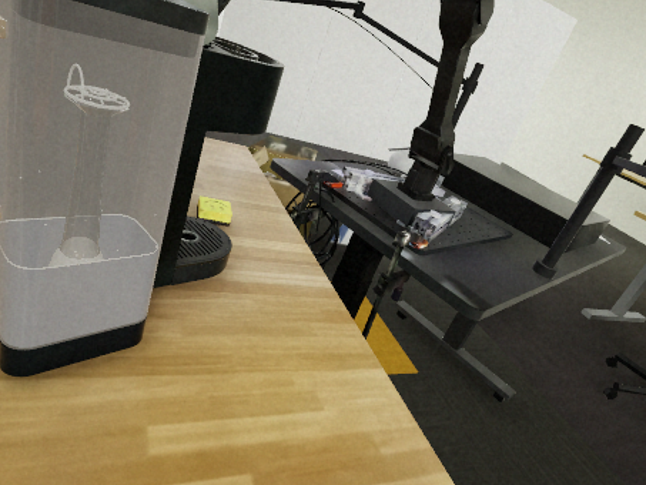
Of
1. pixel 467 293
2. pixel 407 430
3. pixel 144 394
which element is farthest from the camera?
pixel 467 293

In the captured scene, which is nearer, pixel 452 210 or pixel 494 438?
pixel 452 210

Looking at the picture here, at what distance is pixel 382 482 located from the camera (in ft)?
1.303

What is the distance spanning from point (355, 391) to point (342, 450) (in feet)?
0.266

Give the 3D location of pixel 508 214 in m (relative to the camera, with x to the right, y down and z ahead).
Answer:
(0.537, -0.081, 1.284)

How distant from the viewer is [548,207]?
123.3cm

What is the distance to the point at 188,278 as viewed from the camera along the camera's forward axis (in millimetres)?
551

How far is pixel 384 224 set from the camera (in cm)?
89.7

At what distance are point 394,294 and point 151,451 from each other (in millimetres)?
620

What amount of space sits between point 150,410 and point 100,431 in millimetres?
42

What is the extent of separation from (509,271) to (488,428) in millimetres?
956

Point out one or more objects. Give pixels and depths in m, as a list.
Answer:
- water tank (63, 201): 0.311 m
- drip tray (186, 276): 0.545 m
- yellow whiteboard eraser (216, 216): 0.704 m

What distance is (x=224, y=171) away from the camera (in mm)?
923

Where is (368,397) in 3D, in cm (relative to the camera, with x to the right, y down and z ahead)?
(5.0, 16.9, 48.6)

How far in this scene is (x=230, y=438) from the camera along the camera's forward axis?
0.385 meters

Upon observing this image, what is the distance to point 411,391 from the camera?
1.674 metres

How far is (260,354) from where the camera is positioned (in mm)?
488

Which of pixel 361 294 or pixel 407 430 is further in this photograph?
pixel 361 294
